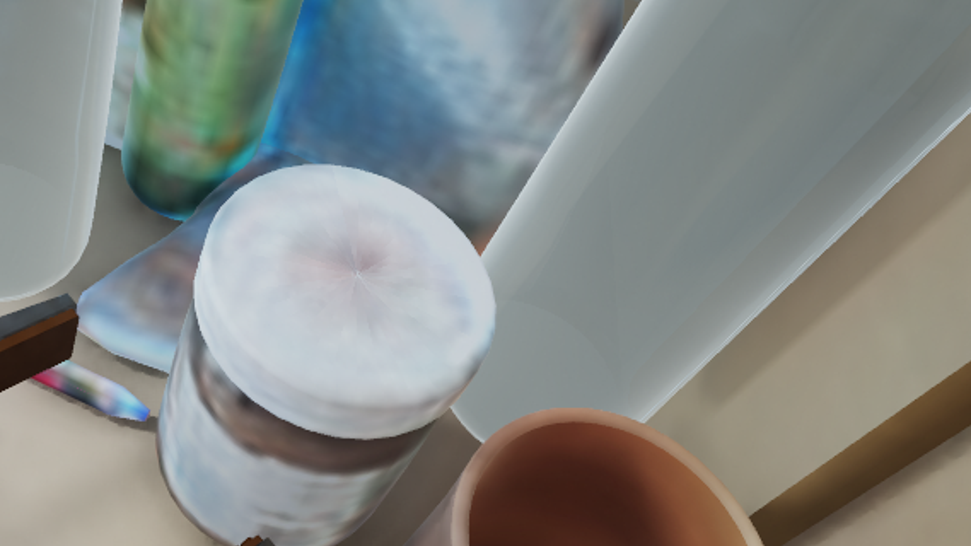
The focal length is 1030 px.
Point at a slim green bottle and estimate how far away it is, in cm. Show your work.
Pixel: (217, 28)
Opposite edges: (140, 36), (284, 63)
Size in pixels = √((284 - 140)² + (63 - 36)²) = 147 px
True size ≈ 5.0 cm
Distance from the camera = focal length · true size / size in pixels = 1030 · 5.0 / 147 = 35.0 cm
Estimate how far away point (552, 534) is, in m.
0.349
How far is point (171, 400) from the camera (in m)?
0.311
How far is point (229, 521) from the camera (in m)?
0.317
